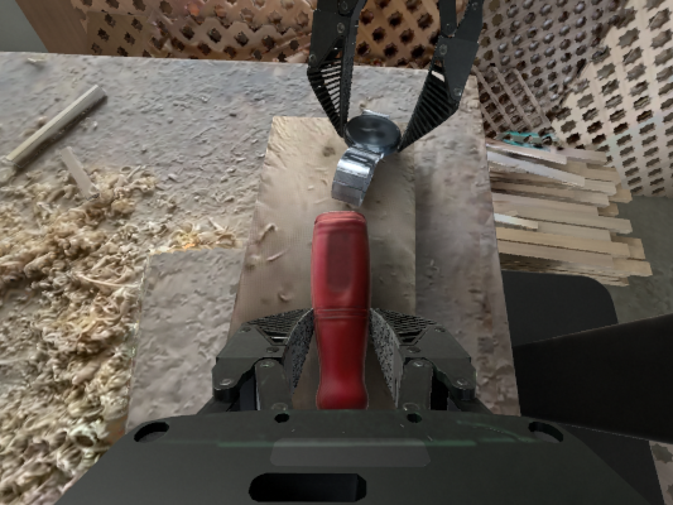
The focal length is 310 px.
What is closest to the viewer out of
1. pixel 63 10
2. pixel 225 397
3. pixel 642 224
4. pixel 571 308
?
pixel 225 397

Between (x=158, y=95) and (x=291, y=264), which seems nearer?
(x=291, y=264)

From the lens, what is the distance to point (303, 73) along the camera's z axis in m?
0.34

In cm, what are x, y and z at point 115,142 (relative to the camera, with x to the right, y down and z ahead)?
(-21.3, -10.6, 30.3)

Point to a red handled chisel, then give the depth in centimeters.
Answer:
(344, 341), 16.7 centimeters

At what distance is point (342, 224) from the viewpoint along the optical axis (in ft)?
0.62

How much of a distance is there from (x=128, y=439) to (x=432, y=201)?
26.3 centimetres

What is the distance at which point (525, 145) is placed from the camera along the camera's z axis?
44.12 inches

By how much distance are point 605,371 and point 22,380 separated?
0.67 meters

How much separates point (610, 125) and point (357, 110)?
4.194 feet

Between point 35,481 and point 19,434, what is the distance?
31 millimetres

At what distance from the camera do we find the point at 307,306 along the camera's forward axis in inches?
8.11

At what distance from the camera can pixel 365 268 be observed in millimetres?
182

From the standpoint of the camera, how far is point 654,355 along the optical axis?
39.2cm

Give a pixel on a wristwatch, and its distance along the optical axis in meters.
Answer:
(356,171), 0.201 meters

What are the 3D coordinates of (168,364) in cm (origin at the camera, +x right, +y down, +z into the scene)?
(-12.0, 8.0, 22.5)

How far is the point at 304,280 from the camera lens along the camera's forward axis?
21.3cm

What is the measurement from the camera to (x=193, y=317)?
23.7 cm
